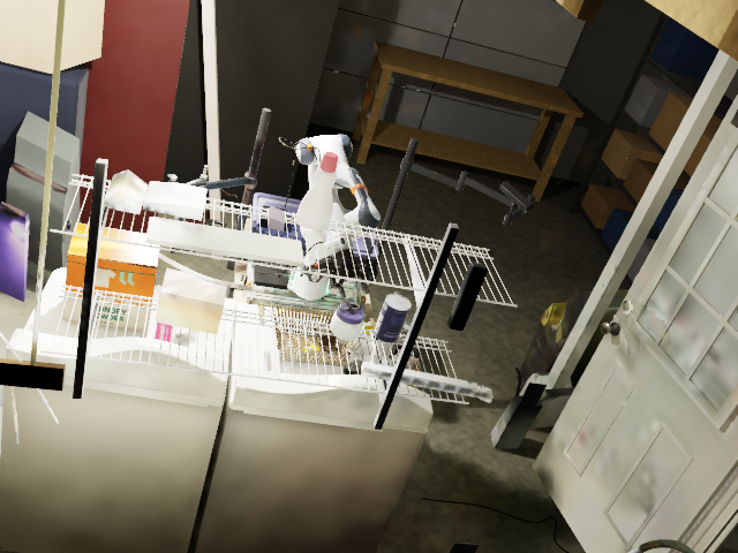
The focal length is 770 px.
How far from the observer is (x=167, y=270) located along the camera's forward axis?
2.236 m

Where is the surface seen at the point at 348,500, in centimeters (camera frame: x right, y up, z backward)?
(-7.4, -82.3, -282.8)

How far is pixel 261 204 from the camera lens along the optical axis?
3.651 m

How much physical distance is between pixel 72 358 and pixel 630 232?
259.2 cm

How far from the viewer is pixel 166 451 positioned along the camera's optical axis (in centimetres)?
260.6

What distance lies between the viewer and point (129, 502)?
2.732 metres

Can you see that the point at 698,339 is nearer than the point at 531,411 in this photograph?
Yes

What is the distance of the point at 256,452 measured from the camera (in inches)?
104.16

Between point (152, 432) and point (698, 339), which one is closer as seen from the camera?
point (152, 432)

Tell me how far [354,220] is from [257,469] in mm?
935

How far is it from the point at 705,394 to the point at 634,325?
42.2 centimetres

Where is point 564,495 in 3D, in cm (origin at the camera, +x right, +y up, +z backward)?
(89.7, -100.9, -354.0)

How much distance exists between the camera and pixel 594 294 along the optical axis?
393.0 cm

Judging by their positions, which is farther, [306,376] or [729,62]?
[729,62]

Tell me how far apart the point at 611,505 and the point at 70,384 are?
2223 millimetres

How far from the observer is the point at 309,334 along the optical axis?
2927 millimetres

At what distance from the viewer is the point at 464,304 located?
209.4 cm
